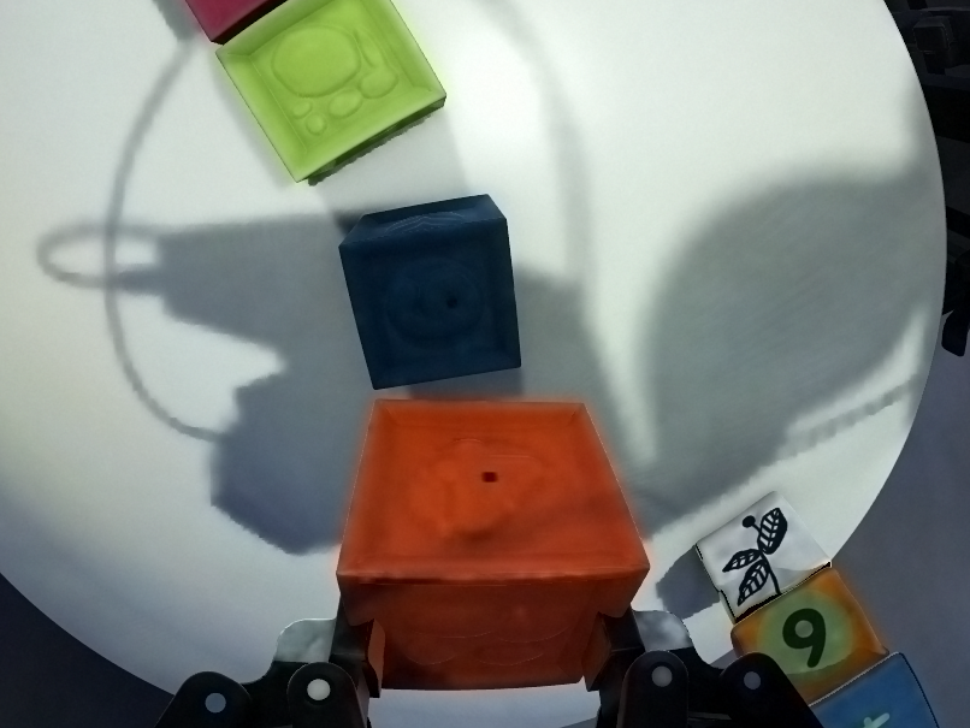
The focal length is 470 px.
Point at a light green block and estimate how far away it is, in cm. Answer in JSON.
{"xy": [356, 65], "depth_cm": 11.7}
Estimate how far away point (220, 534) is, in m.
0.291
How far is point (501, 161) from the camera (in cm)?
17.8
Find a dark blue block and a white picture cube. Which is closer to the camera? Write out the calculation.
Dark blue block: pixel (420, 314), depth ≈ 15.7 cm
White picture cube: pixel (779, 536), depth ≈ 24.9 cm
Compare the depths: 15.7 < 24.9
Closer to the camera: dark blue block
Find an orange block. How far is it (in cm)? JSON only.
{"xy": [450, 504], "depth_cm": 8.8}
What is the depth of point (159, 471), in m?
0.262
